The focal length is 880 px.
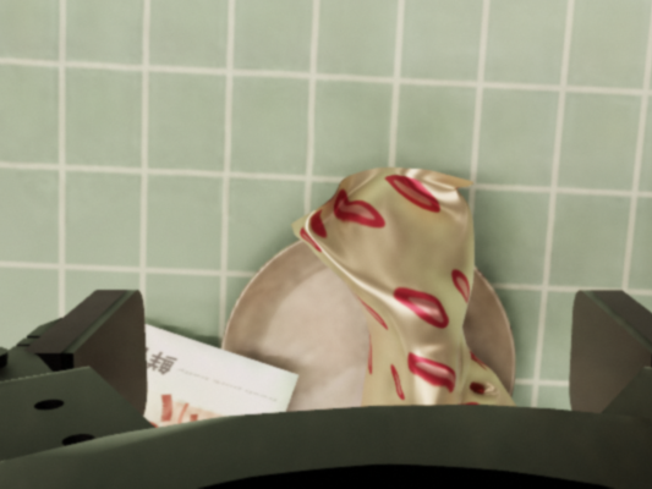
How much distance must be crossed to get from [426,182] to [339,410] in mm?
363

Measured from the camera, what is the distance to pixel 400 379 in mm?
363

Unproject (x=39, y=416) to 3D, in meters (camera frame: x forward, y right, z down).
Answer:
(0.074, -0.024, 0.014)

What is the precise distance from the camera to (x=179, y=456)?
19mm

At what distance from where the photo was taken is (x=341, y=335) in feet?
1.385

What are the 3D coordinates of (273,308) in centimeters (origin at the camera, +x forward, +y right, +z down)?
(42.0, -2.5, 3.1)

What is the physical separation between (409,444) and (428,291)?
0.336 metres

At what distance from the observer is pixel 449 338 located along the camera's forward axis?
35.7 cm

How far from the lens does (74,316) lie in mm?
128

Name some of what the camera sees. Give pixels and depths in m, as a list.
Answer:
- gold packet (421,223): 0.370 m

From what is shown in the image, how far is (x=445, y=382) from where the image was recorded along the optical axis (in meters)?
0.355

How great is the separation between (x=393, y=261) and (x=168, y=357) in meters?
0.125

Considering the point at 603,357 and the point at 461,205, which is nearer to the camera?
the point at 603,357

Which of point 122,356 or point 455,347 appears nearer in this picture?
point 122,356

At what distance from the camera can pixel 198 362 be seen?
1.354 ft

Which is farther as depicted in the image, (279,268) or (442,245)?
(279,268)

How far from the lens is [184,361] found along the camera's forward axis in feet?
1.358

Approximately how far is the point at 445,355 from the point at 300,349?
0.091 m
